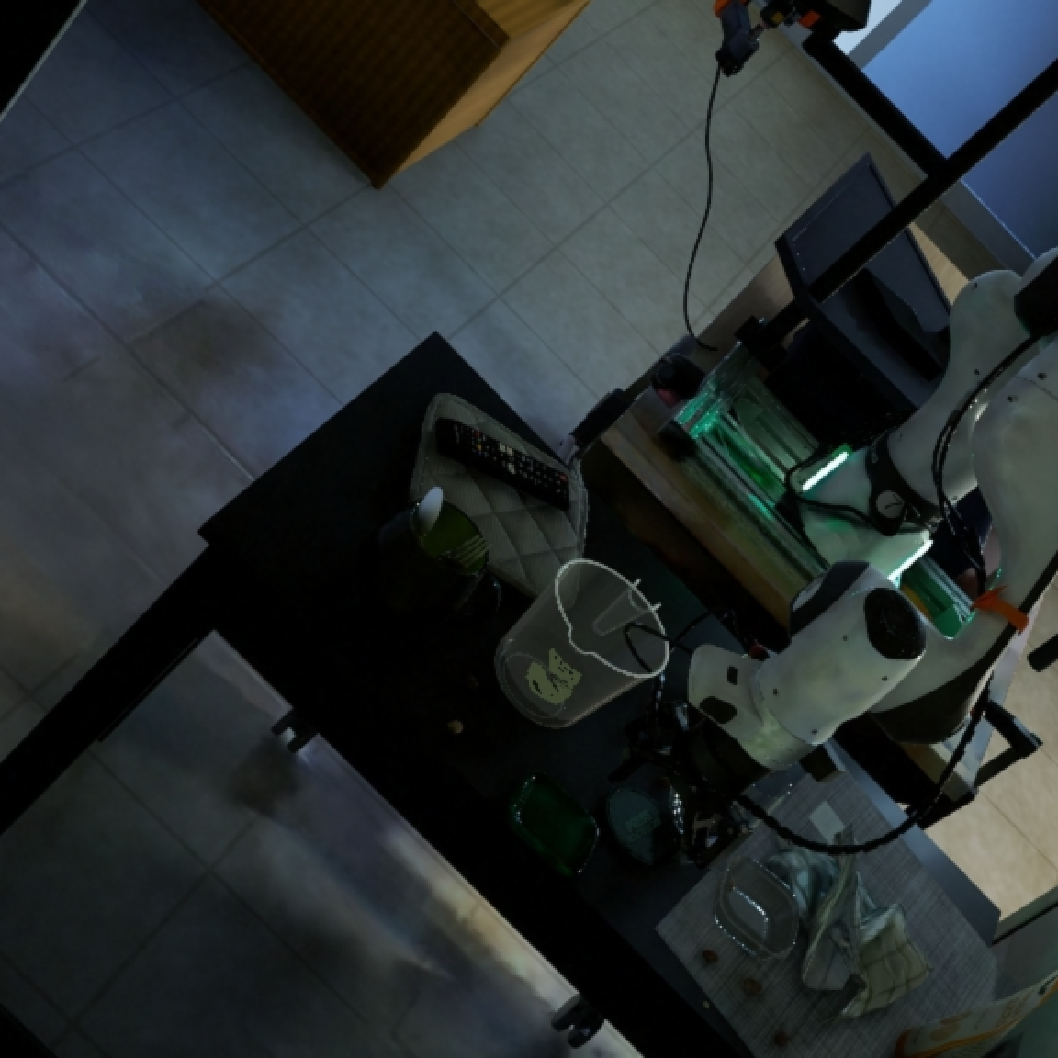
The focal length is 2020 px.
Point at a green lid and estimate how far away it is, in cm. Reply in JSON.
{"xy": [619, 807], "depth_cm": 190.7}
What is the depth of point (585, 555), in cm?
212.9
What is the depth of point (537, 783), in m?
1.854
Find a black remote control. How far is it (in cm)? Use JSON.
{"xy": [507, 461], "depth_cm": 206.4}
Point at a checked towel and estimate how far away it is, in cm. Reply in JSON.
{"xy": [845, 950], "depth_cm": 191.3}
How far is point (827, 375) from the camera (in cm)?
260.5
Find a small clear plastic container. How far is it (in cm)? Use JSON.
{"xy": [759, 924], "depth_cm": 194.9}
